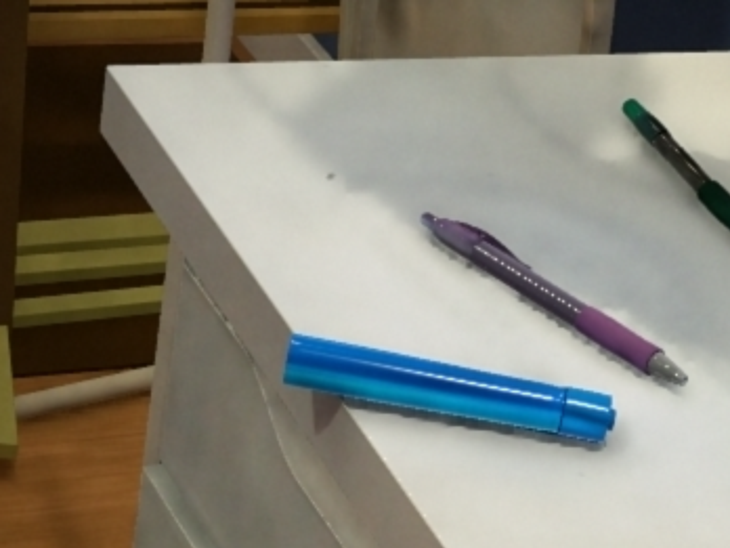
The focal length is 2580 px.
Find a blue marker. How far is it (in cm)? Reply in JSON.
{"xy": [500, 402], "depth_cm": 92.4}
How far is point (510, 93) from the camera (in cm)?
117.6
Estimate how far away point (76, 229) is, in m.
2.43
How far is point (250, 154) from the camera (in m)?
1.07
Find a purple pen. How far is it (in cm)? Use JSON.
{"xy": [550, 299], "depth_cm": 100.6}
